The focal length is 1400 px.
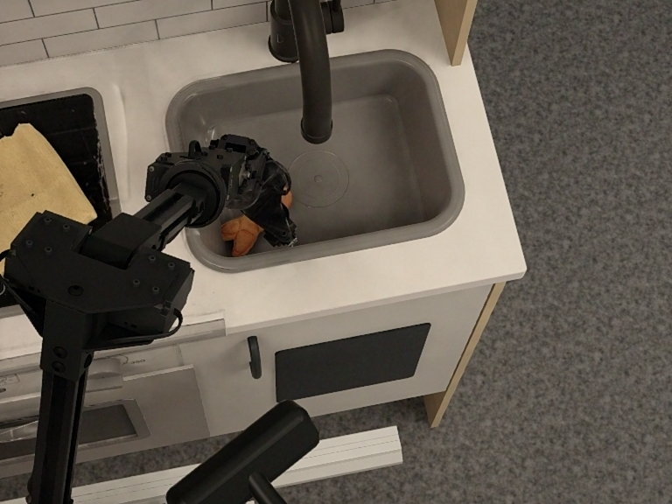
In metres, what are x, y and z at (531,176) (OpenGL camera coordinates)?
(0.269, 0.104, -1.920)

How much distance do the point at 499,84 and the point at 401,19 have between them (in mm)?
715

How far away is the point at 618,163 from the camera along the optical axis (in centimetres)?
193.1

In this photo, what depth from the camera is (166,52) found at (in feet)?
4.109

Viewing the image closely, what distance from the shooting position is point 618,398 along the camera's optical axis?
5.969ft

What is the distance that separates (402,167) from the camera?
1292 mm

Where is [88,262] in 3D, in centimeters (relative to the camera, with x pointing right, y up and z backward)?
(-14.3, -0.6, -81.1)

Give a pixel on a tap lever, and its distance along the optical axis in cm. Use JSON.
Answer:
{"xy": [338, 21], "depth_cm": 121.5}

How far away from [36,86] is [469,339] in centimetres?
49.7

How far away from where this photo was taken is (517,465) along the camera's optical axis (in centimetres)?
178.6

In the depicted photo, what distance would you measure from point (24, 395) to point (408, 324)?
0.357 m

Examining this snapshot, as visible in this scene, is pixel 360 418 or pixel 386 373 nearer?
pixel 386 373

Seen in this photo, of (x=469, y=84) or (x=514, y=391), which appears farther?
(x=514, y=391)

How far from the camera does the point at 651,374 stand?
72.11 inches

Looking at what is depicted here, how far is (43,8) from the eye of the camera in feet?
3.829

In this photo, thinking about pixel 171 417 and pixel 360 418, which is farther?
pixel 360 418

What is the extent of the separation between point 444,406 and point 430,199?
19.36 inches

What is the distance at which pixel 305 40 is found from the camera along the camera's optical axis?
1058 millimetres
